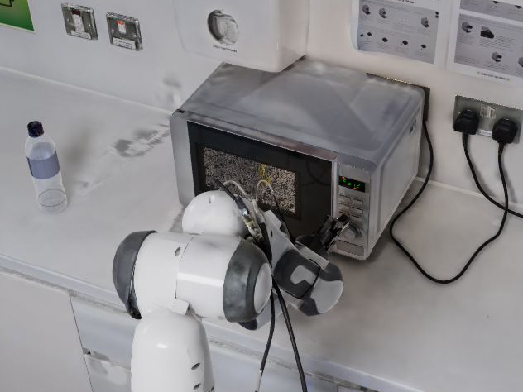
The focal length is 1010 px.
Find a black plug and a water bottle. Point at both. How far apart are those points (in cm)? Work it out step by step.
Black plug: at (502, 134), depth: about 207.7 cm
Water bottle: at (50, 175), depth: about 211.3 cm
Offset in the image plane: about 94.6 cm
Depth offset = 211.3 - 207.7 = 3.6 cm
Straight-line distance = sqrt(offset in the image plane^2 + depth offset^2) = sqrt(94.6^2 + 3.6^2) = 94.7 cm
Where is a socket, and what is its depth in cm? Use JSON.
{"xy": [469, 105], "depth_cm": 209.1}
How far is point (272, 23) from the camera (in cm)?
200.1
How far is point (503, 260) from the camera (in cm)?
208.5
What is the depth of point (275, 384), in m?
2.00
